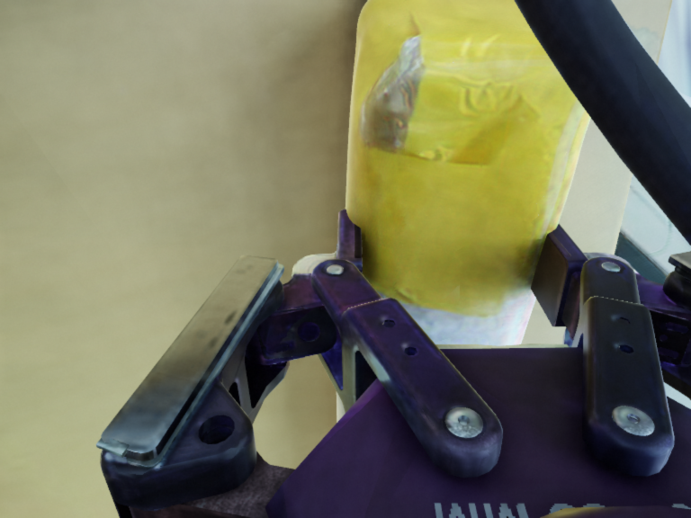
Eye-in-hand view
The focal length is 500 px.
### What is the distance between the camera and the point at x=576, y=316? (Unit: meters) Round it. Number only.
0.13

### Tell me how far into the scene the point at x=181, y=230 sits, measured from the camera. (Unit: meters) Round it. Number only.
0.20

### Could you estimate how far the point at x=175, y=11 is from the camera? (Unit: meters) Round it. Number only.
0.15

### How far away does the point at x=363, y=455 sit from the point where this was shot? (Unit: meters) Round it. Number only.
0.08

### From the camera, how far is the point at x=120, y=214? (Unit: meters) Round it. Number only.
0.19

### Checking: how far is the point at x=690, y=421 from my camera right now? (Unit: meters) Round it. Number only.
0.08

